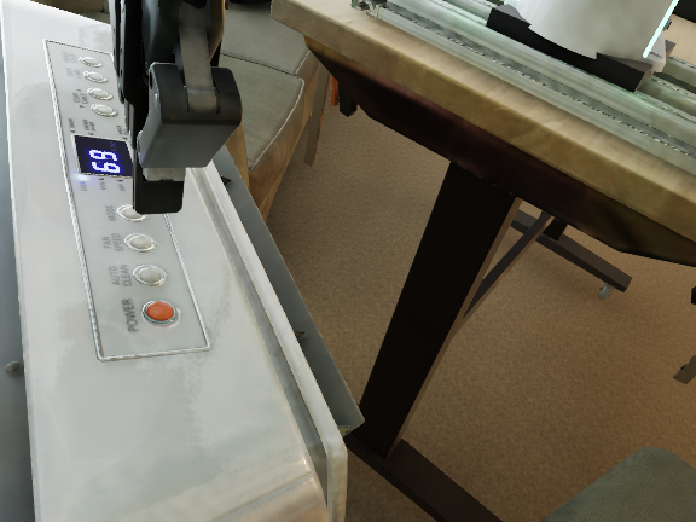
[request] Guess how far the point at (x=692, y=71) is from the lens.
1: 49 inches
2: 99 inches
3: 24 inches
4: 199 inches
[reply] 3
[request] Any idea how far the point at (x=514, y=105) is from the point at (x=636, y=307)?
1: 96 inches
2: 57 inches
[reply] 2
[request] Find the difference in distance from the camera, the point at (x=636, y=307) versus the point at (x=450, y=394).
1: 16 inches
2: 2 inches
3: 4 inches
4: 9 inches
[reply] 1
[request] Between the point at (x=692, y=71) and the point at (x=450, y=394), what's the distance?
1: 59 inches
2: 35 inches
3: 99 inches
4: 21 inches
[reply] 2
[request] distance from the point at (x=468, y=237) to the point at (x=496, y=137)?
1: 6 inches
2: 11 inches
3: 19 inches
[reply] 1
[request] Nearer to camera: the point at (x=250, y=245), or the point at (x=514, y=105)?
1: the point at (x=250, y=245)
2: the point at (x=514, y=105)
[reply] 1
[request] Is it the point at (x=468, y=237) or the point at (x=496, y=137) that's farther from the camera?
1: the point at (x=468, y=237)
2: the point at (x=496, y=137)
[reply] 1
